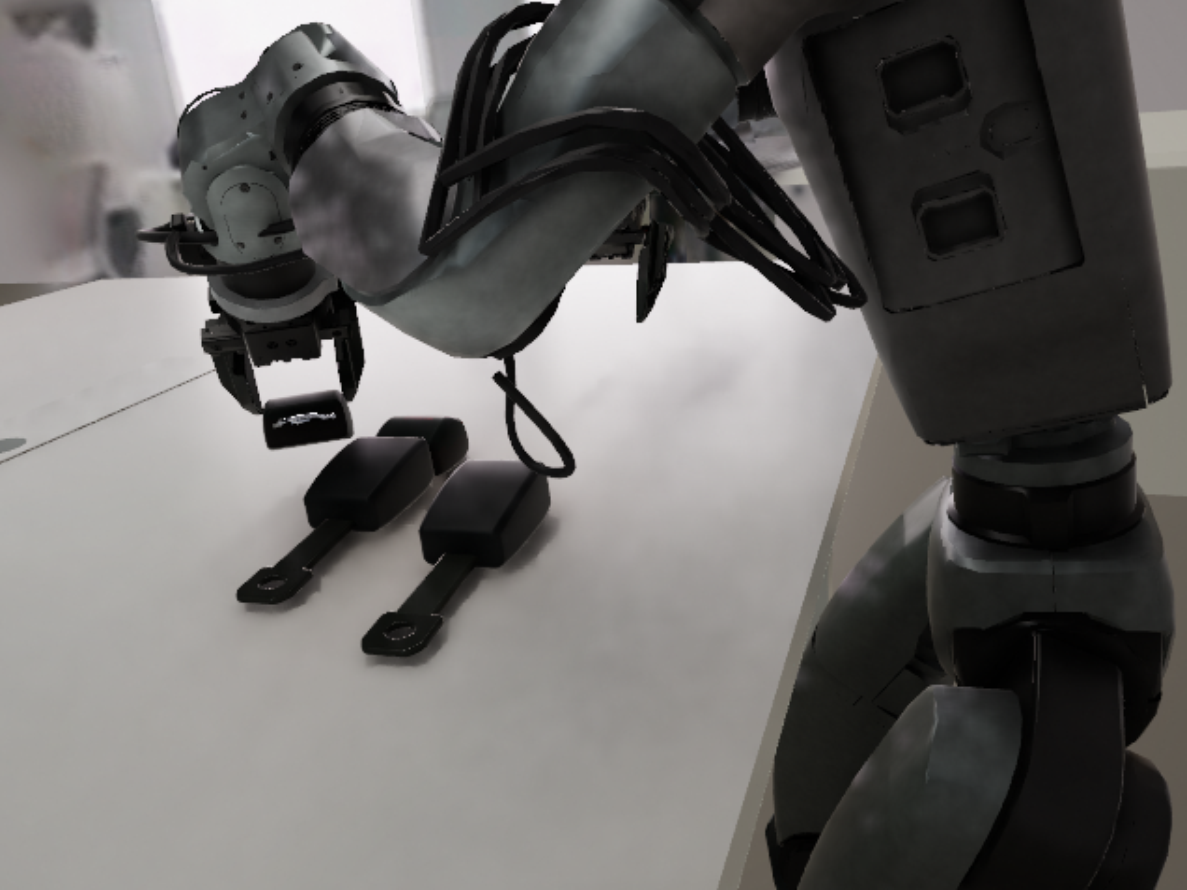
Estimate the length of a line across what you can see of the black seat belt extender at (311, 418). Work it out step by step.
True size ≈ 5.0 cm
Edge pixels: (263, 426), (350, 412)
Size in pixels = sqrt((350 - 263)^2 + (426 - 412)^2) = 88 px
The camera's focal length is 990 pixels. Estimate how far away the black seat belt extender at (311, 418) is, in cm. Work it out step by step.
Distance from the camera = focal length * true size / size in pixels = 990 * 5.0 / 88 = 56.2 cm
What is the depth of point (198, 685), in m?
0.420
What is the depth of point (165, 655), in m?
0.446
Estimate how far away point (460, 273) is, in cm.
33.2
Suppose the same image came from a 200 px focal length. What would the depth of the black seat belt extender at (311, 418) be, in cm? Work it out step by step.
Distance from the camera = focal length * true size / size in pixels = 200 * 5.0 / 88 = 11.4 cm
